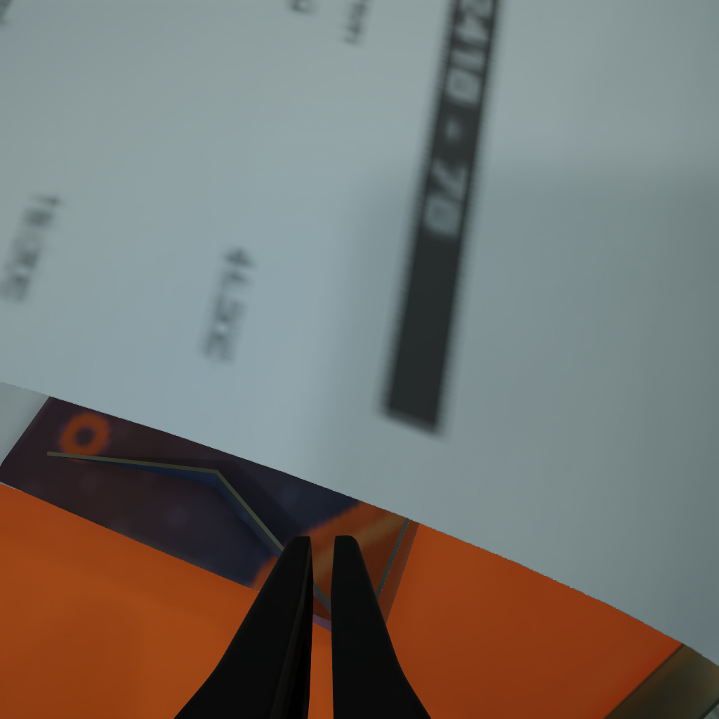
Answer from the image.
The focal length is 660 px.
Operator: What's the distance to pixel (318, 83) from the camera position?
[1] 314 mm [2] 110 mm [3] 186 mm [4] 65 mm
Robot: 4
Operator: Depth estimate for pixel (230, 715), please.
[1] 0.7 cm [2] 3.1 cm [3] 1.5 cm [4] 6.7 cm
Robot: 4
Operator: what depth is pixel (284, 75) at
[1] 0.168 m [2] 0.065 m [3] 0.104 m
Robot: 2
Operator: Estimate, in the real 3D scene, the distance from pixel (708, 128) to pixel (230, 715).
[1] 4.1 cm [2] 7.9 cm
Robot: 2
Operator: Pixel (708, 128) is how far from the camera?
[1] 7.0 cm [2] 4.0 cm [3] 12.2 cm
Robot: 1
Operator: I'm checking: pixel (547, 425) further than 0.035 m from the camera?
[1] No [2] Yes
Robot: 2
